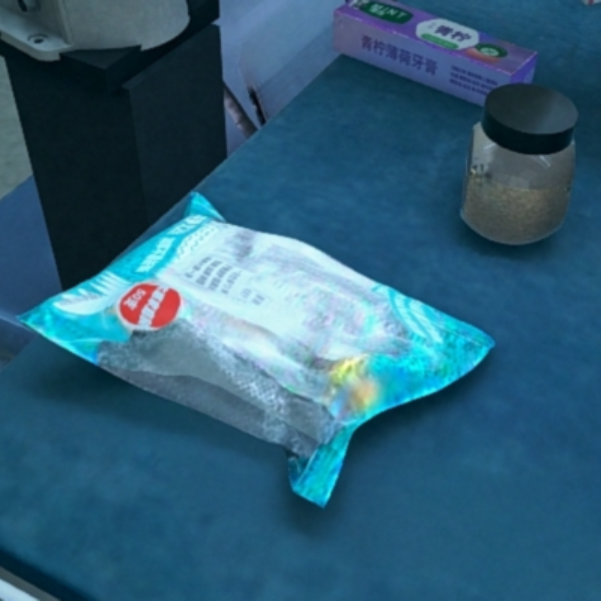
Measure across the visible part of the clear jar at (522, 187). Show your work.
Actual size ≈ 7.5 cm
Endpoints: (464, 177), (570, 196)
Size in the image = √((570 − 464)² + (196 − 177)²) = 108 px
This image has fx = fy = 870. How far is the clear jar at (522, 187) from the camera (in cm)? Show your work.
Depth = focal length × actual size ÷ size in the image = 870 × 7.5 ÷ 108 = 60.4 cm
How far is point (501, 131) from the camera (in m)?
0.580
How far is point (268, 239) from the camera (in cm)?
55.4
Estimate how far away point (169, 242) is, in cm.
54.2
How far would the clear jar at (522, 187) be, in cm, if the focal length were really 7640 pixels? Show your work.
Depth = focal length × actual size ÷ size in the image = 7640 × 7.5 ÷ 108 = 530.6 cm
